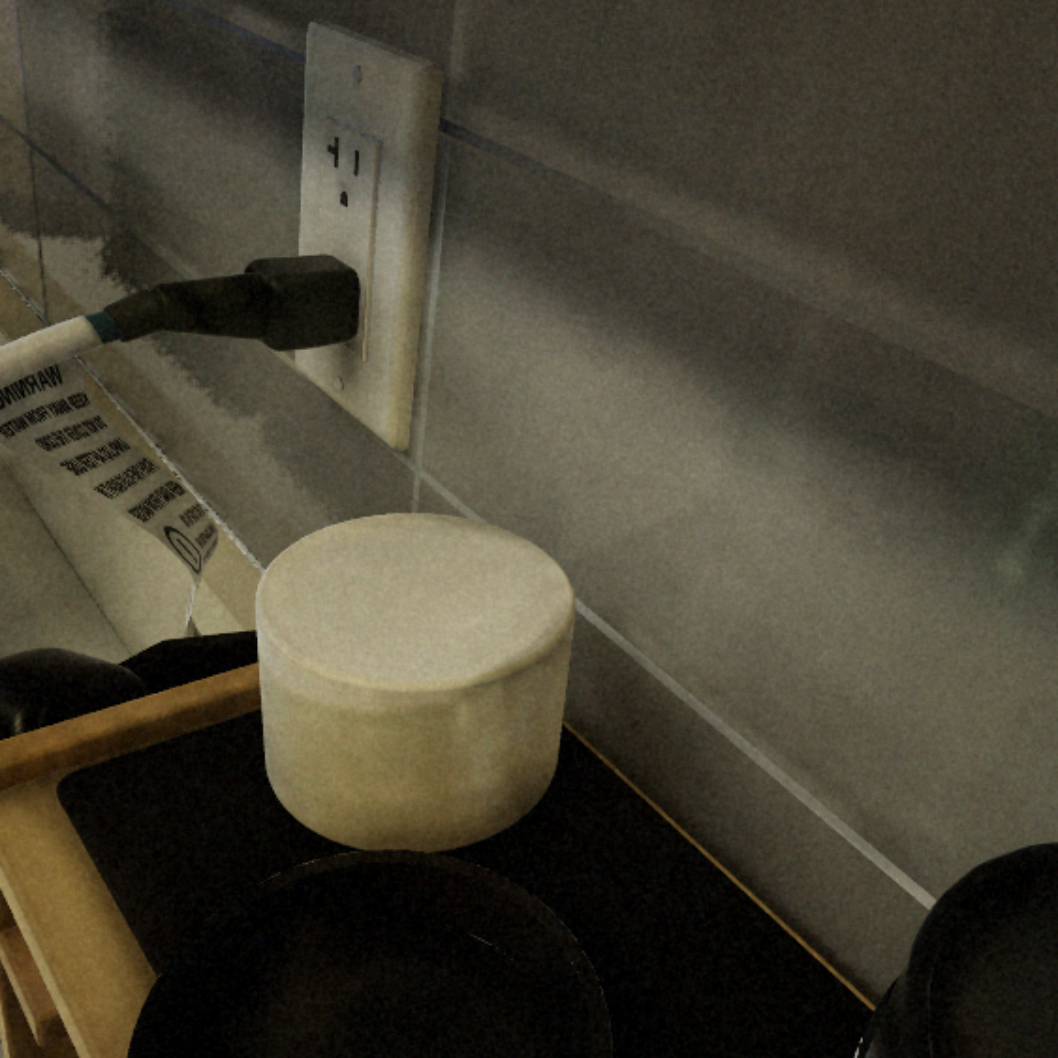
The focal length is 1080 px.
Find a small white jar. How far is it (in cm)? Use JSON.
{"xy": [433, 660], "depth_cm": 19.5}
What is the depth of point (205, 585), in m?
0.440
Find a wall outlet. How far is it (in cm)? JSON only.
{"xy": [373, 228], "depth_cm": 31.5}
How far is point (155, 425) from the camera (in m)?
0.525
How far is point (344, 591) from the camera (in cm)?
21.0
